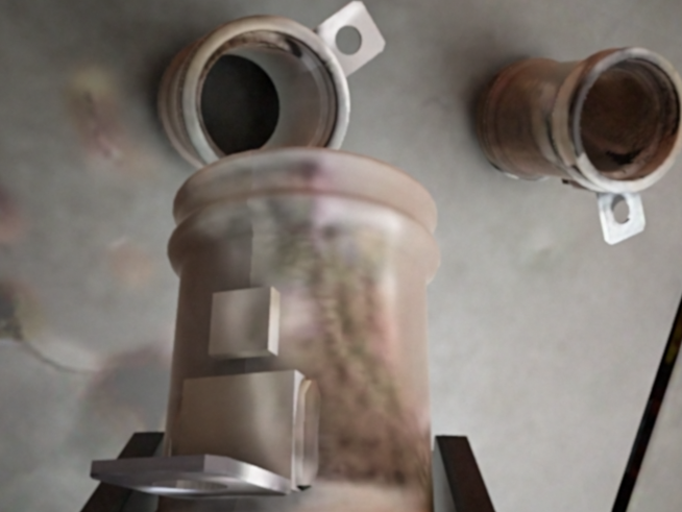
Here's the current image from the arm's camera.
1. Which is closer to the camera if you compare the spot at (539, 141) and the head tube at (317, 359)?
The head tube at (317, 359)
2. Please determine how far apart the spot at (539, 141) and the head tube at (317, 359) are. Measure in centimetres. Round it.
22 cm
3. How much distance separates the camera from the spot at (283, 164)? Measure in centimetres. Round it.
14 cm
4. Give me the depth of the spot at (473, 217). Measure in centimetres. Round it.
37 cm
